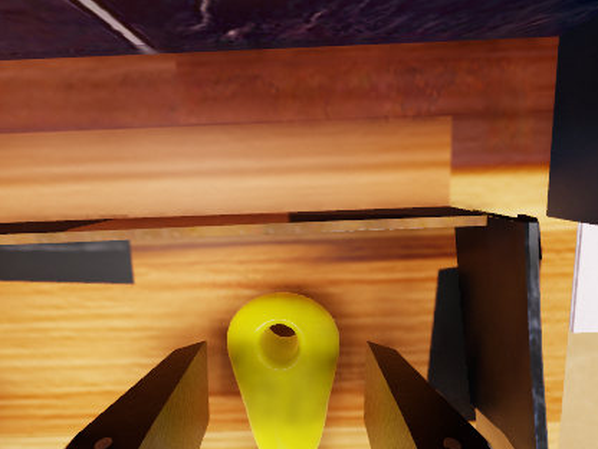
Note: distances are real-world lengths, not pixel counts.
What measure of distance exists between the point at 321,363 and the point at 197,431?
3.7 cm

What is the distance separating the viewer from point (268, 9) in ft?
0.215

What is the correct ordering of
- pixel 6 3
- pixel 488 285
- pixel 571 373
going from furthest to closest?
pixel 571 373, pixel 488 285, pixel 6 3

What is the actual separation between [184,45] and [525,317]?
0.350 ft

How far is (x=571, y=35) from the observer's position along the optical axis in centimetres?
8.2

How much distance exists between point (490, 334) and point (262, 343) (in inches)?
2.44

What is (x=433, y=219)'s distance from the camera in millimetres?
75

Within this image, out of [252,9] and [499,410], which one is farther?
[499,410]

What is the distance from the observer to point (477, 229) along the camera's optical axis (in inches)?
3.29

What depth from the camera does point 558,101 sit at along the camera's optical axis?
0.087 metres

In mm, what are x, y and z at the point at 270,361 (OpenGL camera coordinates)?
(-7, -37, -85)

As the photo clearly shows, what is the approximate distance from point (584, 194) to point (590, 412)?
231 mm

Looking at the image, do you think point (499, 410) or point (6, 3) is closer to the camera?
point (6, 3)

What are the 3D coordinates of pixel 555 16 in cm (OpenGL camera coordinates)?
(6.1, 5.0, -7.4)

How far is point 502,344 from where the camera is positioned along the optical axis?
3.20 inches

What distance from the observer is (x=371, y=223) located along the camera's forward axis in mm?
75

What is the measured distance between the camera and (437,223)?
75mm
